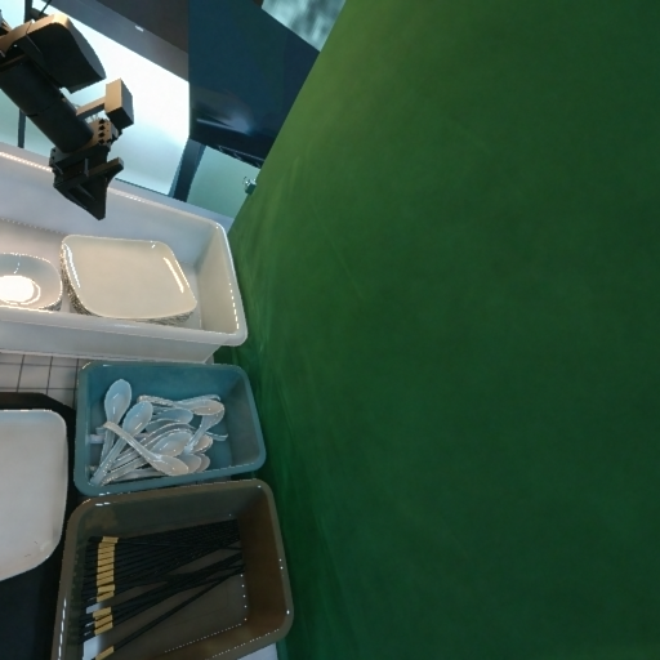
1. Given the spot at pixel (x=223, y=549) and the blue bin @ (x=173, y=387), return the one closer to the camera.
The spot at pixel (x=223, y=549), I think.
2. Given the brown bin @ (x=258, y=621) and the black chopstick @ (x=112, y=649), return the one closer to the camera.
The black chopstick, I think.
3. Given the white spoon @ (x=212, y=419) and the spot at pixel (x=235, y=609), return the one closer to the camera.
The spot at pixel (x=235, y=609), I think.
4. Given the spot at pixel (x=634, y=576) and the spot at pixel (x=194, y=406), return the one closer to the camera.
The spot at pixel (x=634, y=576), I think.
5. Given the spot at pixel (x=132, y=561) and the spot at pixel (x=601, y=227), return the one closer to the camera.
The spot at pixel (x=601, y=227), I think.
